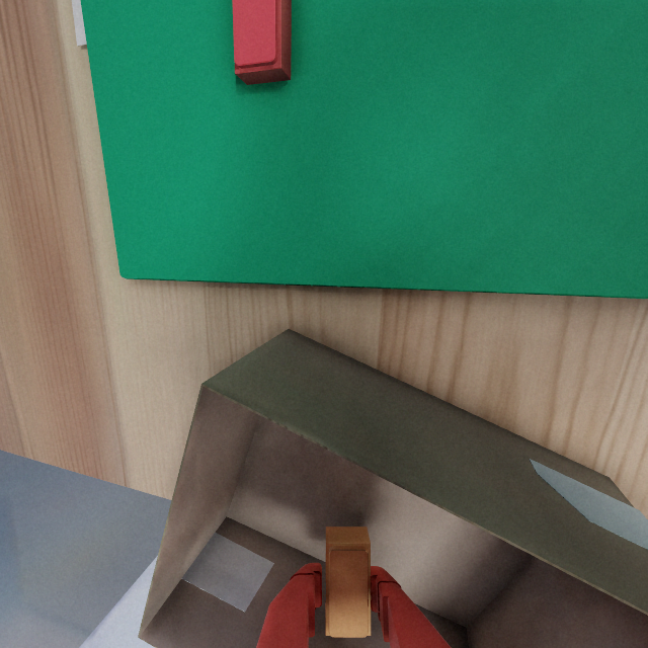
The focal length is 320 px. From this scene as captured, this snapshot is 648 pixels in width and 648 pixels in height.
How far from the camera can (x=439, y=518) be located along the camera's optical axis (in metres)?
0.131

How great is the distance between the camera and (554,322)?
10.6cm

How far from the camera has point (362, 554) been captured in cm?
11.1

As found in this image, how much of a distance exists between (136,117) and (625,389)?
0.196 metres

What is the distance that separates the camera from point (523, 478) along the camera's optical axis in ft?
0.299

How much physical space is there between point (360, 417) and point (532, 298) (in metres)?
0.070

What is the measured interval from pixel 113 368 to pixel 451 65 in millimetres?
190

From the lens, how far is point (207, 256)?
0.126 meters

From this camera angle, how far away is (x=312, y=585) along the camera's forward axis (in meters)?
0.106

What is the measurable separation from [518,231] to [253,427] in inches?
4.88

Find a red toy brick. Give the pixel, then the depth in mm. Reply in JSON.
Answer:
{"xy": [265, 29], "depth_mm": 93}

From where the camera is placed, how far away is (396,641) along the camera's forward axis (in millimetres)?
90

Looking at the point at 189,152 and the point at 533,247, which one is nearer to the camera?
the point at 533,247

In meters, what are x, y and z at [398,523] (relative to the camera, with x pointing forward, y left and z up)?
(0.137, -0.032, -0.085)

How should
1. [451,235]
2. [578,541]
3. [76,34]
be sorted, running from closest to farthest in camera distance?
[578,541] → [451,235] → [76,34]

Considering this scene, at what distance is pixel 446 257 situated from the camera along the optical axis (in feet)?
0.334

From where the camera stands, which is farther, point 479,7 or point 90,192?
point 90,192

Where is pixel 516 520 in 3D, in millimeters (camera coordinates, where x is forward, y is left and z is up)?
(74, -44, -45)
